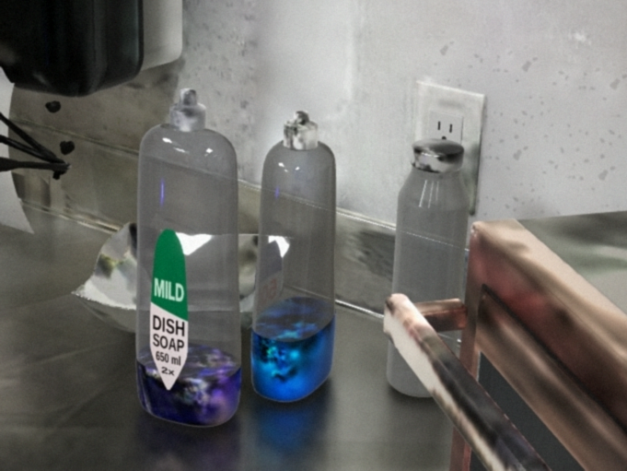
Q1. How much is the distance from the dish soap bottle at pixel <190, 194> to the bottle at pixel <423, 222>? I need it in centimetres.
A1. about 19.6 centimeters

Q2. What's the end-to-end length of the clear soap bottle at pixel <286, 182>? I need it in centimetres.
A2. about 21.9 centimeters

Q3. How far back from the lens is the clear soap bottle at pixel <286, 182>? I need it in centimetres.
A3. about 98.5 centimeters

